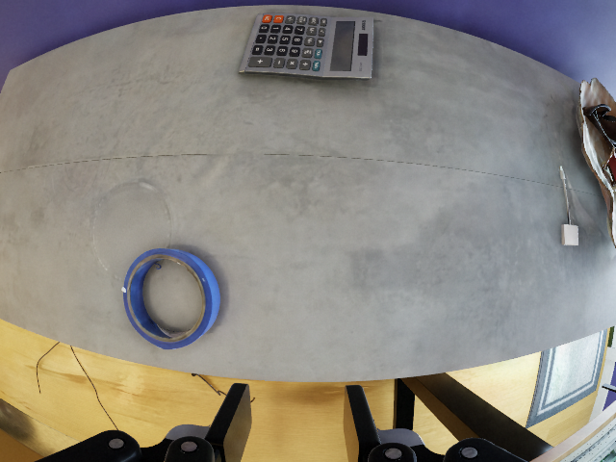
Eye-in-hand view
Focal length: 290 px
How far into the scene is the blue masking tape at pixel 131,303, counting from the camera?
23.1 cm.
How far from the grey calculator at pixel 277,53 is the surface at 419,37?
18.8 cm.
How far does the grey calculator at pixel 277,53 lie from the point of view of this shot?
27.0 cm.
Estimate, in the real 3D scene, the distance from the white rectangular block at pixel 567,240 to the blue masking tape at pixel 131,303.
51.8 cm.
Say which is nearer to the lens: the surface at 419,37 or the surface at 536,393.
The surface at 419,37.
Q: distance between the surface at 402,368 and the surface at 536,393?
149.3 cm.
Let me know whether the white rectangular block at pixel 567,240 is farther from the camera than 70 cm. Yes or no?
No.
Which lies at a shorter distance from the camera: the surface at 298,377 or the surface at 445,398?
The surface at 298,377.
